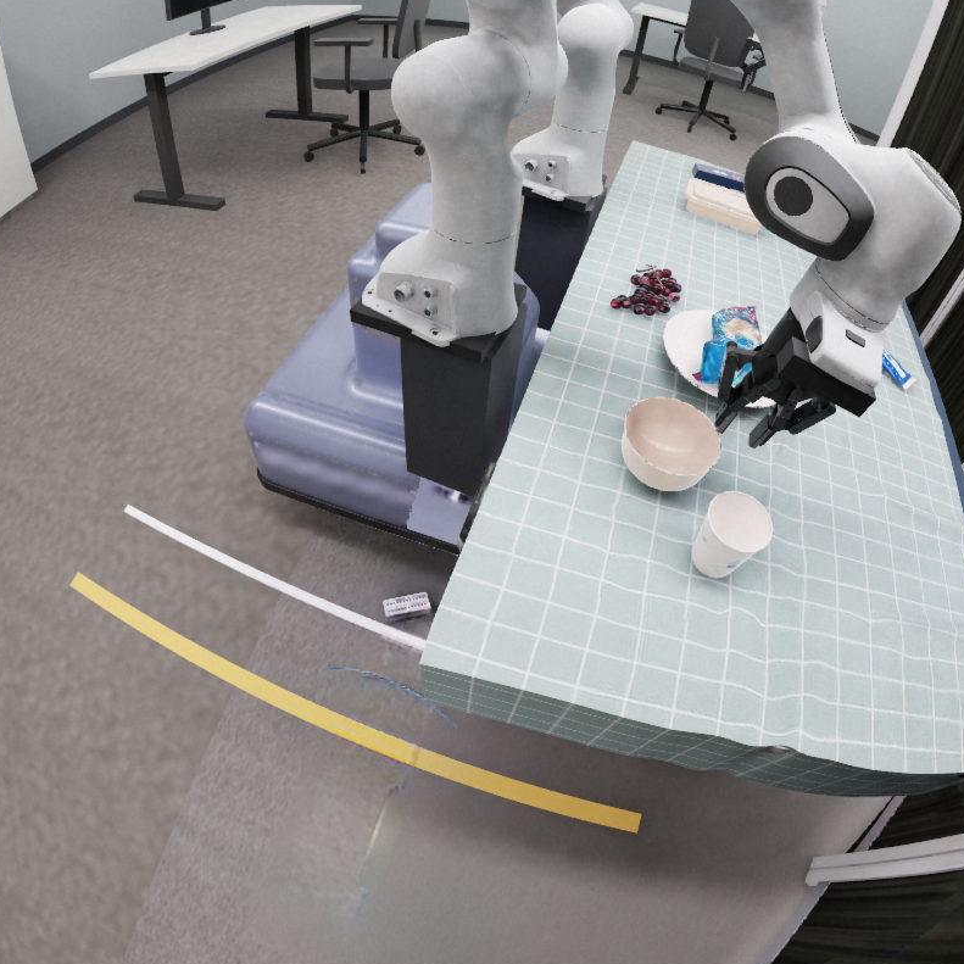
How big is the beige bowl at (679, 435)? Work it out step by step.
Physical span ~ 11.6 cm
Opposite edges: (631, 407), (701, 477)
Span in the image = sqrt((701 - 631)**2 + (477 - 407)**2) = 99 px
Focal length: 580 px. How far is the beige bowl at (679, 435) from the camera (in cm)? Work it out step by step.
Distance from the camera = focal length * physical span / span in the image = 580 * 11.6 / 99 = 68.0 cm
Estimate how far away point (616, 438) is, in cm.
70.8
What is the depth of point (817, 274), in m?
0.439
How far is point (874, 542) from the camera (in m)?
0.657
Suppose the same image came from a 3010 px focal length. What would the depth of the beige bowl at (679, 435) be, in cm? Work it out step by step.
Distance from the camera = focal length * physical span / span in the image = 3010 * 11.6 / 99 = 352.7 cm
